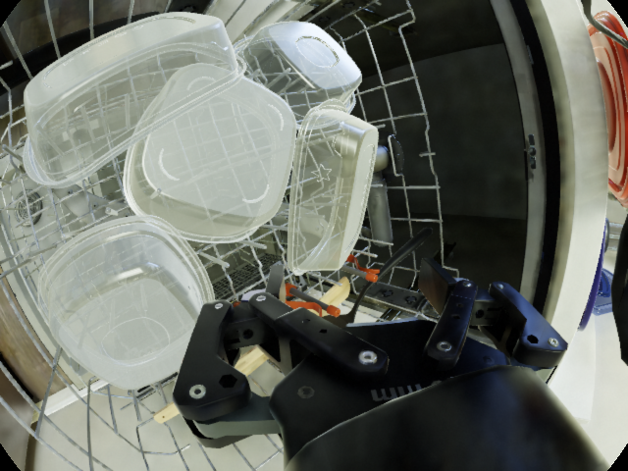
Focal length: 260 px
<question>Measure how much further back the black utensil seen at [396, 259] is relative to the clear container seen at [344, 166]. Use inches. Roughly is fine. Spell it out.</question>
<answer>Seven inches.</answer>
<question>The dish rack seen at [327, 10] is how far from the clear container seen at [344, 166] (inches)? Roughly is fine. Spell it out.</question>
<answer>Ten inches.</answer>
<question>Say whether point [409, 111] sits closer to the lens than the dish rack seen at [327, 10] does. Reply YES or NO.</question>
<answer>NO.</answer>
